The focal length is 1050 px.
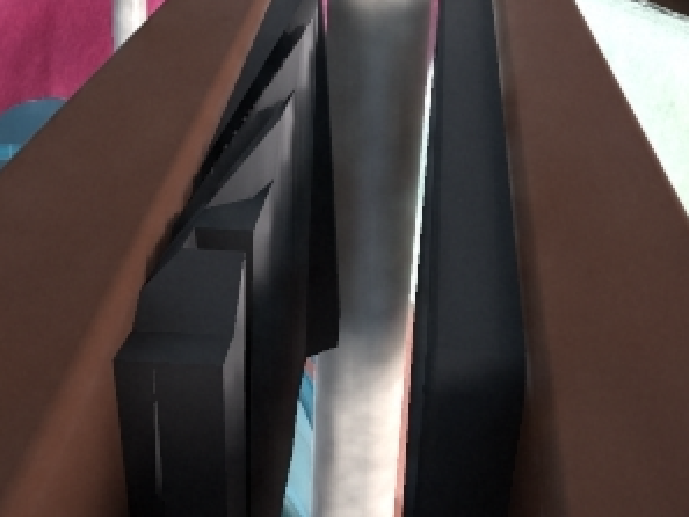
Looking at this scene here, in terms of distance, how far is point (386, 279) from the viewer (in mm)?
72

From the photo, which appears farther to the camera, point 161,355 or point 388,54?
point 388,54

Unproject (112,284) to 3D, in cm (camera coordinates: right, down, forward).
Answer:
(-0.7, 0.1, 3.3)

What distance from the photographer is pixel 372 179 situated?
0.07 metres

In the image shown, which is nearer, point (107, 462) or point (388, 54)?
point (107, 462)

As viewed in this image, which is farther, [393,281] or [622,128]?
[393,281]

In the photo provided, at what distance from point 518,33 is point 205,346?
27mm

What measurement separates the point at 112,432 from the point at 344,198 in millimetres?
38

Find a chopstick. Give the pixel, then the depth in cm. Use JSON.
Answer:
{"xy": [372, 147], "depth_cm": 6.6}

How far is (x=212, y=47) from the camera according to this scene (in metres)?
0.05

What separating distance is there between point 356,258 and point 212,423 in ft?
0.13

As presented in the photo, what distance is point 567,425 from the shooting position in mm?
28

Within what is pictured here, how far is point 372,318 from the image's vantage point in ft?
0.24

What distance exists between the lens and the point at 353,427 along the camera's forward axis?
79 millimetres

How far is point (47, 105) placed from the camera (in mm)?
219

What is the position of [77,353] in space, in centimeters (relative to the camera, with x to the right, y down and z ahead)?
(-0.7, 0.3, 3.0)

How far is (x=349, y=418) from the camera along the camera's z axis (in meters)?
0.08
